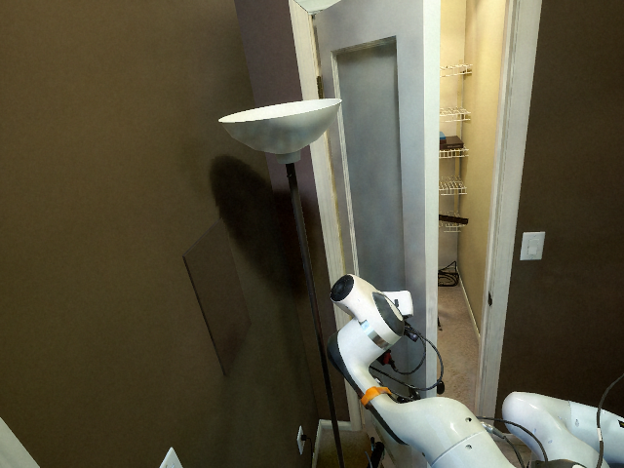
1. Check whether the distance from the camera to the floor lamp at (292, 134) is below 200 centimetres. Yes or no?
Yes.
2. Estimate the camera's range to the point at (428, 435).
Approx. 57.4 centimetres.
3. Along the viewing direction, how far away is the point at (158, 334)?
Approx. 71.0 centimetres.
